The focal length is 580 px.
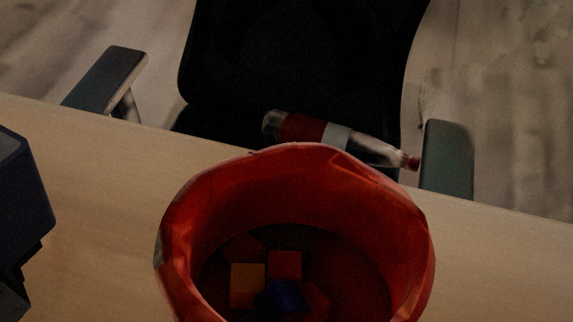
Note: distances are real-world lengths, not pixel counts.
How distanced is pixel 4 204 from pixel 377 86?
0.842m

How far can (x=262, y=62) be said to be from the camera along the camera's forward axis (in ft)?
3.823

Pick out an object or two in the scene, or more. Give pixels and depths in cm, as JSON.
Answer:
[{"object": "toy block", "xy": [267, 302], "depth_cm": 44.5}]

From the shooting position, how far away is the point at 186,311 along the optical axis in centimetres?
38.8

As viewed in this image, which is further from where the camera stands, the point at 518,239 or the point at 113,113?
the point at 113,113

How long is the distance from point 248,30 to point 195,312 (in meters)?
0.836

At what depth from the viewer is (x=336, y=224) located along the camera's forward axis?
1.748 feet

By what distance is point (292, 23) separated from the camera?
43.80 inches

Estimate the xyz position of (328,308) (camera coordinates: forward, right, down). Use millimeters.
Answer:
(472, 34, 120)

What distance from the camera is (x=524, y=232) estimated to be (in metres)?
0.701

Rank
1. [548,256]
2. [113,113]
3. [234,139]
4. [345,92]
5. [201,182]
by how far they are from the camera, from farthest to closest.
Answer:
[234,139]
[345,92]
[113,113]
[548,256]
[201,182]

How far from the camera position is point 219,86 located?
4.075 ft

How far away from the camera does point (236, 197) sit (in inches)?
19.38

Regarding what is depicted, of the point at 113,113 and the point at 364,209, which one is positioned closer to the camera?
the point at 364,209

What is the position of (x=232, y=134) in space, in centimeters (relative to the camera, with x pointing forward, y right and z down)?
(122.4, -11.4, -5.6)

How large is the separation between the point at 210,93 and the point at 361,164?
2.863ft

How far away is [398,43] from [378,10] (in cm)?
7.2

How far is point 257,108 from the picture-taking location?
125.9 centimetres
